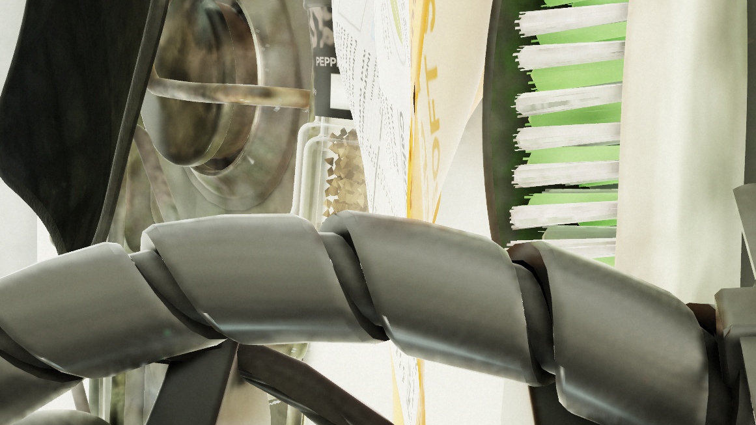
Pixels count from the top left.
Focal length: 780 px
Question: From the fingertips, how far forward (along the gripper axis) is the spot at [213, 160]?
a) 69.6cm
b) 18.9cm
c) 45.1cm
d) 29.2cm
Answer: d

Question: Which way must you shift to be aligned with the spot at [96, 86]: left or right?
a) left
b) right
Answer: a

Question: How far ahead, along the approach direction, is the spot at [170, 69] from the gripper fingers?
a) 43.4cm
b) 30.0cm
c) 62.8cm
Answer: b

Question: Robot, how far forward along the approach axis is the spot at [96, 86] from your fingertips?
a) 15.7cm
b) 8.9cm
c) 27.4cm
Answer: c

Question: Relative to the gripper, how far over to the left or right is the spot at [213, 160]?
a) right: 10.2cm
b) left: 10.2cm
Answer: b

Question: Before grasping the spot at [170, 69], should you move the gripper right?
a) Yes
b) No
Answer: b

